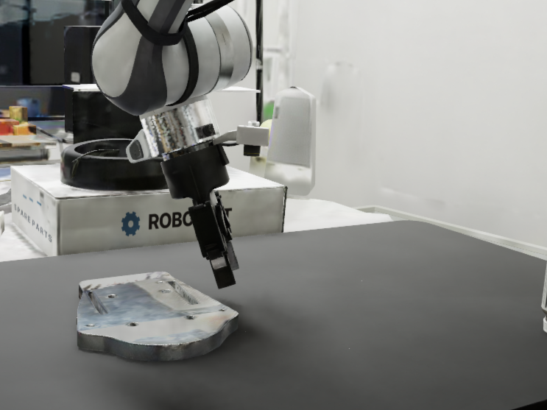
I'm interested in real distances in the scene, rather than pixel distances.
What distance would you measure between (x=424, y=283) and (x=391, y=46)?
1613mm

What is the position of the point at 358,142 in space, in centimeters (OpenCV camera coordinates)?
(30.5, -22.5, 275.7)

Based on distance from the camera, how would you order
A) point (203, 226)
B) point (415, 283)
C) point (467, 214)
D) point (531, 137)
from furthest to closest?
point (467, 214) > point (531, 137) > point (415, 283) > point (203, 226)

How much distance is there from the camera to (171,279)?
1034 mm

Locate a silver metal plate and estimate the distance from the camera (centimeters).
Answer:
[159,303], 93.7 centimeters

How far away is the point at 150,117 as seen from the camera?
88.9 centimetres

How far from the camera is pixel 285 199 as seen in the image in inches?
54.80

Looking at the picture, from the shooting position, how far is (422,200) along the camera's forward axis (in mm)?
2560

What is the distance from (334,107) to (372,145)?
229 mm

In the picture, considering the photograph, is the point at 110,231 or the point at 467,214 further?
the point at 467,214

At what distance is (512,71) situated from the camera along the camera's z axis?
88.84 inches

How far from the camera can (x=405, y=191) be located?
261.2 cm

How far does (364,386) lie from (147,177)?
612 millimetres

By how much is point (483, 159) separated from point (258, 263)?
136.6 centimetres

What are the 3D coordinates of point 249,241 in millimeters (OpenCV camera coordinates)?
(-42, 64, 1320)

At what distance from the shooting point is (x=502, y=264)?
125.1cm

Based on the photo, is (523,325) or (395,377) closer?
(395,377)

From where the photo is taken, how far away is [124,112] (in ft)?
4.693
